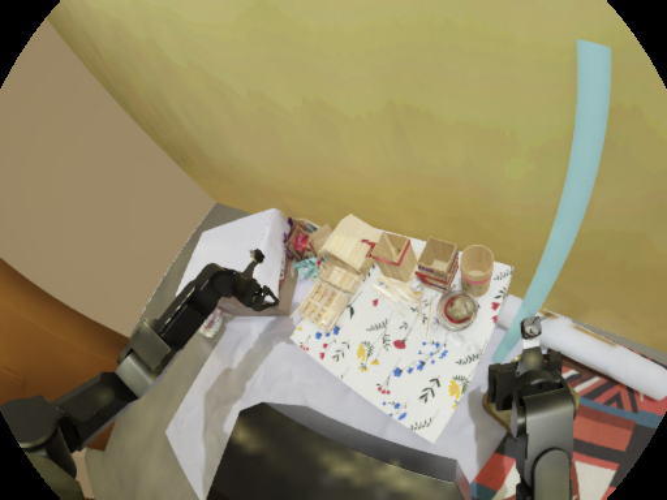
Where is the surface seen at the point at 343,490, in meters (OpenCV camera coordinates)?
(0.020, 0.489, 0.355)

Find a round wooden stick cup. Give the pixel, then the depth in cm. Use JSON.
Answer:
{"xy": [478, 283], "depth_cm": 45.4}

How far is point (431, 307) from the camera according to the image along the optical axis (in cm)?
55.2

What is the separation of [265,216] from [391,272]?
560 millimetres

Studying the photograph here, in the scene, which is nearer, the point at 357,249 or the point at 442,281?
the point at 442,281

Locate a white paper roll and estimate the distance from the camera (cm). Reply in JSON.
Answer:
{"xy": [566, 331], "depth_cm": 42.7}

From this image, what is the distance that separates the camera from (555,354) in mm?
252

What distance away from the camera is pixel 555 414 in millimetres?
151

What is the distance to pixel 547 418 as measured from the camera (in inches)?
6.06

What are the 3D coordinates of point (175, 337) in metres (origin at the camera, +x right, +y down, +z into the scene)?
(-0.356, 0.198, 0.474)

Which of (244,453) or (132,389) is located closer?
(132,389)

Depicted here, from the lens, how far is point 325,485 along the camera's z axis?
0.374 meters

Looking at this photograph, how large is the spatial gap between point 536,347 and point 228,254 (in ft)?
3.181

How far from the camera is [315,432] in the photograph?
456 millimetres

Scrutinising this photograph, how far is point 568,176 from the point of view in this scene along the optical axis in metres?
0.200

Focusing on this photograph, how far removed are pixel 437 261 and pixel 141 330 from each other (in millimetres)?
724

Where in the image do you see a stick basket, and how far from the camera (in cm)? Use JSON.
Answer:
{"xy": [438, 254], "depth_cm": 57.7}

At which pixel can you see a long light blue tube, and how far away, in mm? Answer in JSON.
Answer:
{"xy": [593, 132], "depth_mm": 141}

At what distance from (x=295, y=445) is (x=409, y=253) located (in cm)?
52.5

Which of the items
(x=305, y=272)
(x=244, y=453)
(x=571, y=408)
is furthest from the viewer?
(x=305, y=272)

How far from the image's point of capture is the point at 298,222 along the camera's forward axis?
3.311 feet
